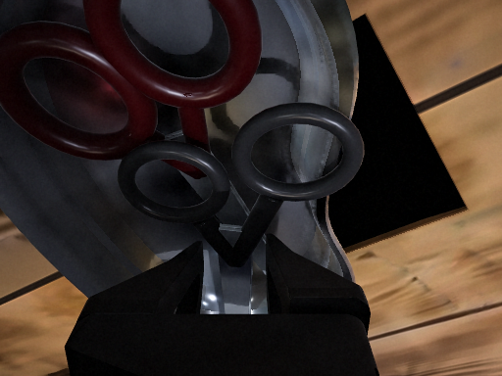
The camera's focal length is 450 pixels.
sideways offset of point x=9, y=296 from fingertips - Left: 14 cm.
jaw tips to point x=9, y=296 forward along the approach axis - 5 cm.
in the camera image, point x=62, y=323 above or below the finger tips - Below.
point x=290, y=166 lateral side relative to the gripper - Right.
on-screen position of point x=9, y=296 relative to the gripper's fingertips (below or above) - Below.
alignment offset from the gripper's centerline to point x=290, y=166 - Right: 2 cm / up: 4 cm.
